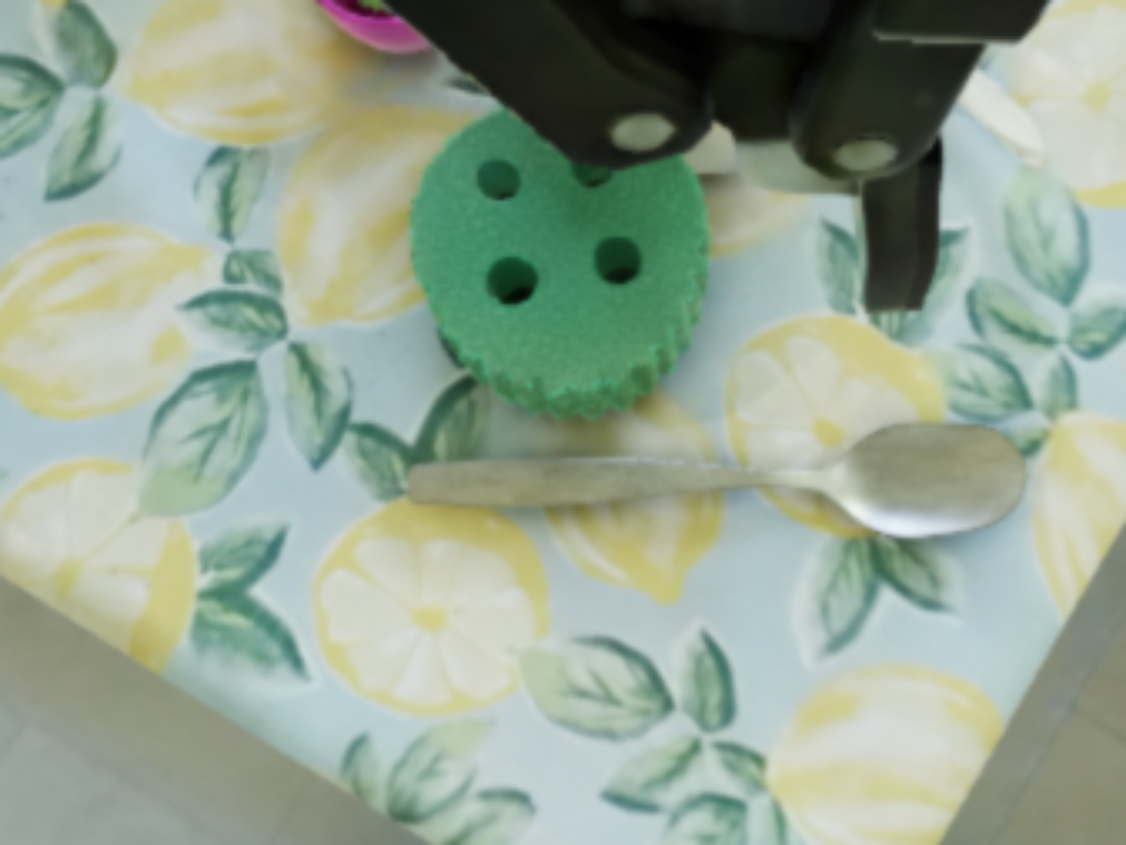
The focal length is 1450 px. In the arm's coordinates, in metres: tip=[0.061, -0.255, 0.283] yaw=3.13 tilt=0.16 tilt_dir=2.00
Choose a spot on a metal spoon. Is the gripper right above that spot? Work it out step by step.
Metal spoon: pixel (883, 499)
Where the gripper would land: (825, 543)
Offset right in the picture ~ 0.021 m
Offset up in the picture ~ 0.013 m
Picture right, in the arm's axes = (cos(yaw), sin(yaw)) = (cos(3.13), sin(3.13)) = (-1.000, 0.012)
Picture up, in the arm's axes = (-sin(yaw), cos(yaw)) = (-0.012, -1.000)
Move = offset right * picture right + offset up * picture up = 0.021 * (-1.000, 0.012) + 0.013 * (-0.012, -1.000) = (-0.021, -0.013) m
Goal = tip + move = (0.061, -0.255) + (-0.021, -0.013) = (0.040, -0.268) m
Length of the move = sqrt((-0.021)**2 + (-0.013)**2) = 0.025 m
Lined up (within 0.02 m)? 0.025 >= 0.02, so no
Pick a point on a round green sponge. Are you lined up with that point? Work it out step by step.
Round green sponge: pixel (476, 252)
Where the gripper would land: (825, 543)
Offset right in the picture ~ -0.108 m
Offset up in the picture ~ 0.096 m
Picture right, in the arm's axes = (cos(yaw), sin(yaw)) = (cos(3.13), sin(3.13)) = (-1.000, 0.012)
Picture up, in the arm's axes = (-sin(yaw), cos(yaw)) = (-0.012, -1.000)
Move = offset right * picture right + offset up * picture up = -0.108 * (-1.000, 0.012) + 0.096 * (-0.012, -1.000) = (0.107, -0.097) m
Goal = tip + move = (0.061, -0.255) + (0.107, -0.097) = (0.168, -0.352) m
Length of the move = sqrt(0.107**2 + (-0.097)**2) = 0.144 m
Lined up (within 0.02 m)? 0.144 >= 0.02, so no
